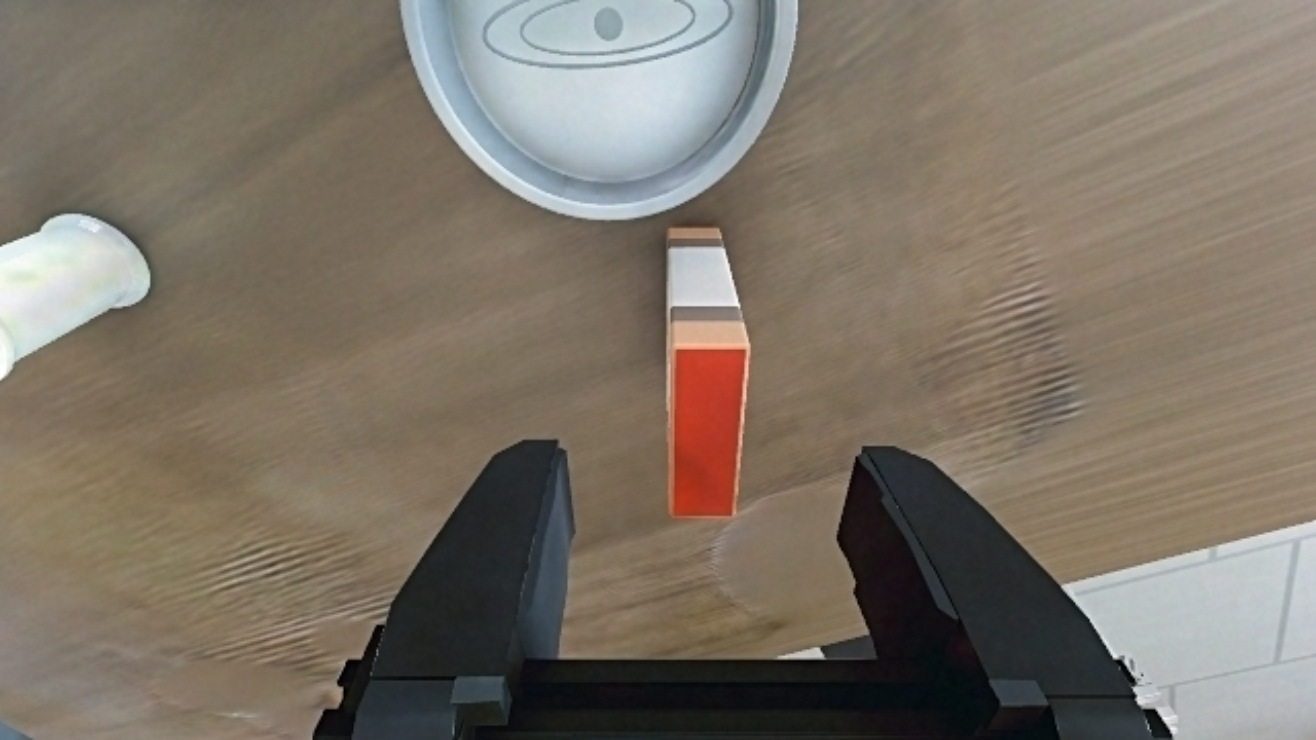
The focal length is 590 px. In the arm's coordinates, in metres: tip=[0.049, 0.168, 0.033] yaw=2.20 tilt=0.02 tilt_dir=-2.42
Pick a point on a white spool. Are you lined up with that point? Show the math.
White spool: at (85, 268)
Where the gripper would land: (701, 430)
Offset right in the image ≈ -0.169 m
Offset up in the image ≈ 0.014 m
Image right, in the arm's axes = (cos(yaw), sin(yaw)) = (cos(2.20), sin(2.20)) = (-0.589, 0.808)
Image up, in the arm's axes = (-sin(yaw), cos(yaw)) = (-0.808, -0.589)
Move = offset right · image right + offset up · image up = -0.169 · (-0.589, 0.808) + 0.014 · (-0.808, -0.589) = (0.088, -0.145) m
New position = tip + move = (0.049, 0.168) + (0.088, -0.145) = (0.137, 0.023) m
Distance to move = √(0.088² + (-0.145)²) = 0.170 m
Lined up (within 0.02 m)? 0.170 ≥ 0.02, so no
